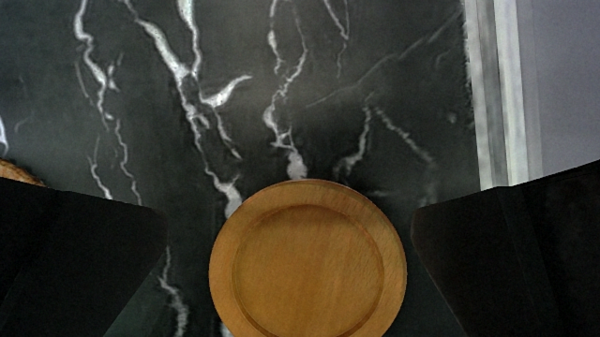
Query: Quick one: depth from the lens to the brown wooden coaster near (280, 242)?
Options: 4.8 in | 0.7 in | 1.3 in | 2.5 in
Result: 4.8 in
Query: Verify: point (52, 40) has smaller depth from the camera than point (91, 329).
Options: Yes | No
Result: No
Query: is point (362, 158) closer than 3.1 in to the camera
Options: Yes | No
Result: No
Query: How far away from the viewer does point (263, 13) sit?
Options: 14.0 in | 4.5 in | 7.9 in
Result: 4.5 in
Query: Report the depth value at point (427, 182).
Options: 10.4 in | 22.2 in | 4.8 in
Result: 4.8 in
